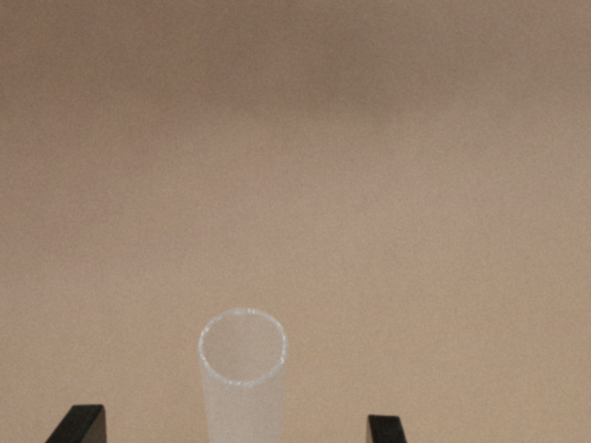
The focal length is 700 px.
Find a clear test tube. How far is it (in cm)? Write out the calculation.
Location: (253, 442)
Opposite edges: (207, 424), (283, 424)
Apparent size = 283 − 207 = 76 px
Real size ≈ 1.7 cm
Depth = focal length × real size ÷ apparent size = 700 × 1.7 ÷ 76 = 15.7 cm
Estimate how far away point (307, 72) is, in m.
0.34
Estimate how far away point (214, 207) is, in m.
0.32
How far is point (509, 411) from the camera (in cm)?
32.3
